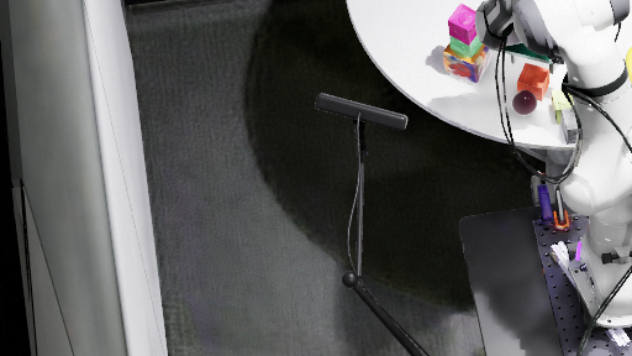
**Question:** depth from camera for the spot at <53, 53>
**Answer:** Roughly 3.49 m.

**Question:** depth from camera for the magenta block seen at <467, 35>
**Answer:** Roughly 5.02 m.

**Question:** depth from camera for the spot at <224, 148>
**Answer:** Roughly 6.00 m.

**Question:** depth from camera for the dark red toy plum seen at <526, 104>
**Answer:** Roughly 5.06 m.

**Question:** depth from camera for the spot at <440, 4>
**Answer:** Roughly 5.29 m.

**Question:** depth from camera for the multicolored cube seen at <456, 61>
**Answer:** Roughly 5.11 m.

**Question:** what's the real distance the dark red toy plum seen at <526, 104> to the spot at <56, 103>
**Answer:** Around 1.86 m, point to point.

